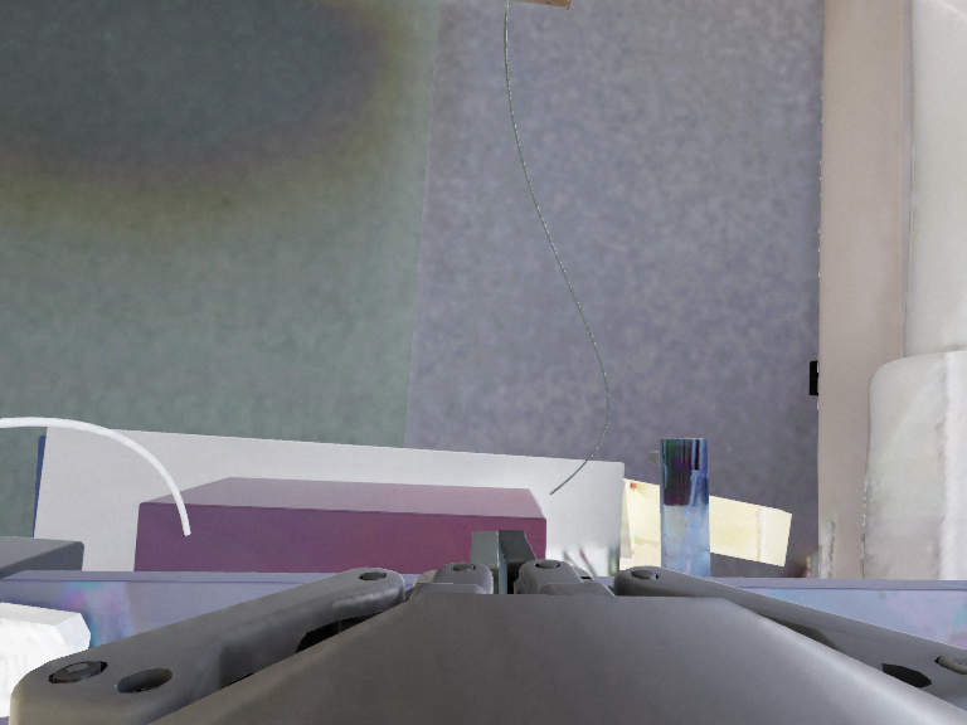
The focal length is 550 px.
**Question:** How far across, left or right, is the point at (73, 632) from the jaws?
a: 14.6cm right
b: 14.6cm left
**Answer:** b

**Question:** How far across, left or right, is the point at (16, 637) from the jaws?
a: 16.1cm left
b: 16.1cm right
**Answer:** a

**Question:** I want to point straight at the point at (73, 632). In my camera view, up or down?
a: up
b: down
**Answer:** b

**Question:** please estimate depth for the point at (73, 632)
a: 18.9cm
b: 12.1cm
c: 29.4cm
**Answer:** a

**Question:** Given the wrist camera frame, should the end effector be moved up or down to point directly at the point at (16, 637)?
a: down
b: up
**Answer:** a

